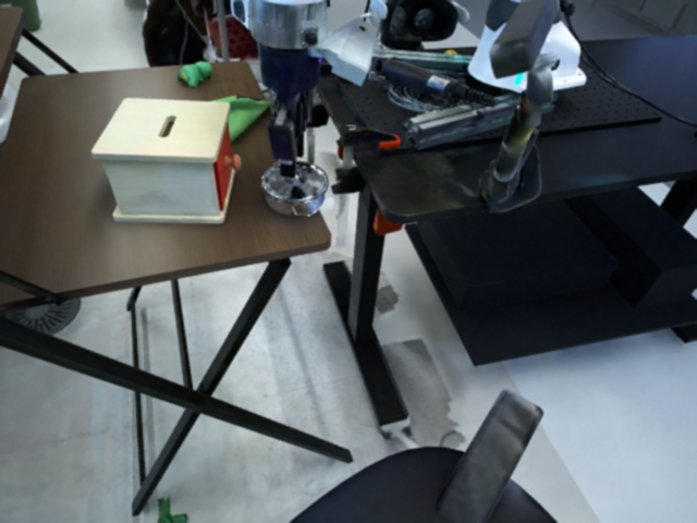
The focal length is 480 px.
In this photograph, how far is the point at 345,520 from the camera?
1.043 ft

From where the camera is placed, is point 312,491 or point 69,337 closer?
point 312,491

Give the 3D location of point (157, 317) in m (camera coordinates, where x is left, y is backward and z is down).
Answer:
(0.570, -1.425, 0.167)

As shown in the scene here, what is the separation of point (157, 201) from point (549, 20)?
20.26 inches

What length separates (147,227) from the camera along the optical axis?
2.164 feet

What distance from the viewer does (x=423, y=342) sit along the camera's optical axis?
143.6cm

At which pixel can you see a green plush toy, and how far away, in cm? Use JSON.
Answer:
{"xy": [196, 74], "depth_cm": 96.1}

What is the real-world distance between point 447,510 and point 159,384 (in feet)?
1.742

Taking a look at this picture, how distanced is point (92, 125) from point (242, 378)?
2.435 ft

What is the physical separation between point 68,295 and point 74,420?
2.559 ft

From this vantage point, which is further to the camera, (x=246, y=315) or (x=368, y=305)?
(x=368, y=305)

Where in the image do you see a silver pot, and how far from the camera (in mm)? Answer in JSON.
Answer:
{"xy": [295, 207], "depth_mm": 681}

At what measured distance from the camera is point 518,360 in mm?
1418

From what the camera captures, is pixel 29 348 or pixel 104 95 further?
pixel 104 95

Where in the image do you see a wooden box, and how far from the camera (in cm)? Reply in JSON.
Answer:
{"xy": [143, 163], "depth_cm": 60.7}

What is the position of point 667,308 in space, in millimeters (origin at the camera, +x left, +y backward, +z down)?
(-904, -1356, 134)

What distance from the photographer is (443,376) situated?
135.7 cm

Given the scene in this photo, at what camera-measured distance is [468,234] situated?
4.509ft

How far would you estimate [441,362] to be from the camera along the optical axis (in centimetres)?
139.1

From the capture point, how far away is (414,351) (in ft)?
4.629
